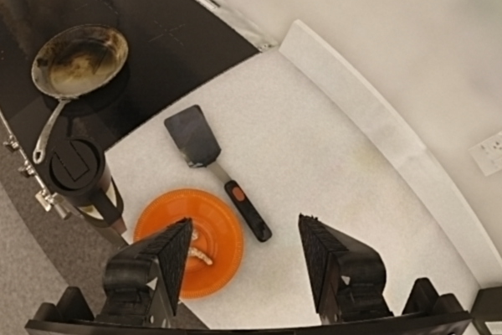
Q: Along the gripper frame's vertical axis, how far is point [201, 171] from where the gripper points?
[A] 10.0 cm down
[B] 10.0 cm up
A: [A] 10.0 cm down
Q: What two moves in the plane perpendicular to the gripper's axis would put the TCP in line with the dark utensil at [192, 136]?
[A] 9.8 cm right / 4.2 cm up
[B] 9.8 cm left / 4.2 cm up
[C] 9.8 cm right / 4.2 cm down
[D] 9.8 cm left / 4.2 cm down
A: [D] 9.8 cm left / 4.2 cm down
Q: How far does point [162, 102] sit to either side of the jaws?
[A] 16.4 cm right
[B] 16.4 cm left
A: [B] 16.4 cm left
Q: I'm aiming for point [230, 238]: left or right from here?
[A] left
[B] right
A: [A] left
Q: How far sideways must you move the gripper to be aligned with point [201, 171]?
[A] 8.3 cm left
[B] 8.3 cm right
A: [A] 8.3 cm left
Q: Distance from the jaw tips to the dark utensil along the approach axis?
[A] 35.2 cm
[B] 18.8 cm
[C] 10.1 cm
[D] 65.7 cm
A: [A] 35.2 cm
